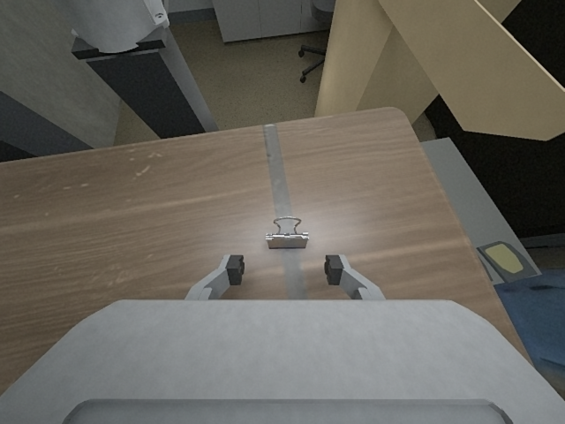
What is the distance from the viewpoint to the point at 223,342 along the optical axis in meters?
0.073

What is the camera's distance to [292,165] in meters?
0.242

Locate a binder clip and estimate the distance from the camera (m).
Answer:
(272, 244), 0.191 m

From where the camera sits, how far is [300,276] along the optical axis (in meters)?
0.195

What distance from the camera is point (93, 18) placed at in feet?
0.935

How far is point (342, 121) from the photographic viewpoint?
0.265m

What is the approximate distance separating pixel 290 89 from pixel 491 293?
72.83 inches

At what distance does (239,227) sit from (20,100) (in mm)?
1640

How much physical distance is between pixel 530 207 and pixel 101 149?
1762 mm

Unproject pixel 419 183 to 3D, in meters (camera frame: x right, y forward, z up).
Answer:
(0.188, 0.229, 0.039)

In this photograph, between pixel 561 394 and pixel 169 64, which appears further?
pixel 561 394

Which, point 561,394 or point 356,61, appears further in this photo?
point 561,394

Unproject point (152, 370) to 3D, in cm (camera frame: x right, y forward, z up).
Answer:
(-5.0, 6.5, -6.1)

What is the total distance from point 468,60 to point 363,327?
572 mm

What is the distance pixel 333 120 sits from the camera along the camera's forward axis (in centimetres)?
26.6

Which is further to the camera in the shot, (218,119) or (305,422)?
(218,119)

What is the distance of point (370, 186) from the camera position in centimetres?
22.9

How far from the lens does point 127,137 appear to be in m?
1.426
